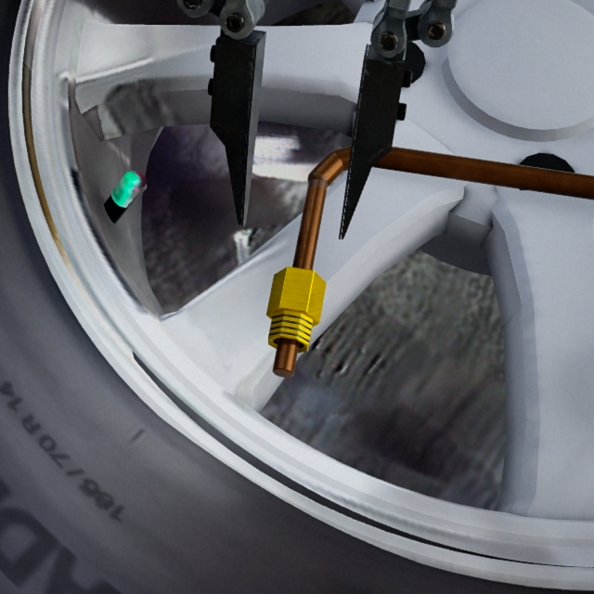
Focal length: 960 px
> Between the point at (361, 26) and the nut located at (291, 285), which is further from where the shot was taken? Tell me briefly.
I think the point at (361, 26).
> Which is the more faraway one, the point at (488, 130) or the point at (58, 541)? Tell me briefly.
The point at (488, 130) is farther.
> Please compare the point at (109, 265) and the point at (10, 551) and say which is nearer to the camera. Tell me briefly.
The point at (10, 551), I think.
> How much distance lies between the nut located at (291, 285) and the point at (123, 32), point to point? Tell me briefly.
Around 133 millimetres.
